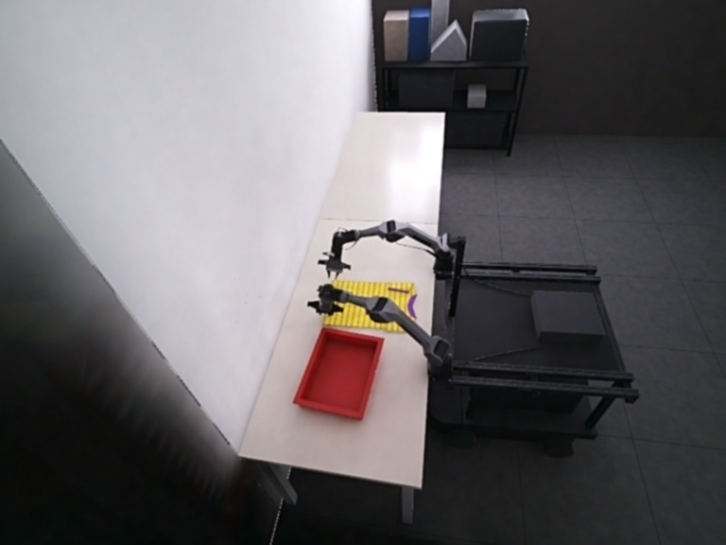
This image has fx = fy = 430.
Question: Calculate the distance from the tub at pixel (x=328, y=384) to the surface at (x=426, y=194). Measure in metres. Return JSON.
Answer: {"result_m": 1.37}

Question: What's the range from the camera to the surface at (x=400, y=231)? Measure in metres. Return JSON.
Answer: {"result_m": 1.96}

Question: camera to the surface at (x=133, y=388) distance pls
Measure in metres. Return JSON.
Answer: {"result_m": 1.02}

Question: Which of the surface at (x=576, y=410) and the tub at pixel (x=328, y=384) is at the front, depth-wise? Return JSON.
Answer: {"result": "tub at pixel (x=328, y=384)"}

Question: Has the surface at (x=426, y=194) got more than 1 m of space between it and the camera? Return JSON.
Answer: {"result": true}

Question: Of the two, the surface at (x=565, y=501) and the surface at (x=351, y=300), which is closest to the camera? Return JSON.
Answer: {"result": "surface at (x=351, y=300)"}

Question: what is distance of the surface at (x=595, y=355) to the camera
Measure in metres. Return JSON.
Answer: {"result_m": 1.81}

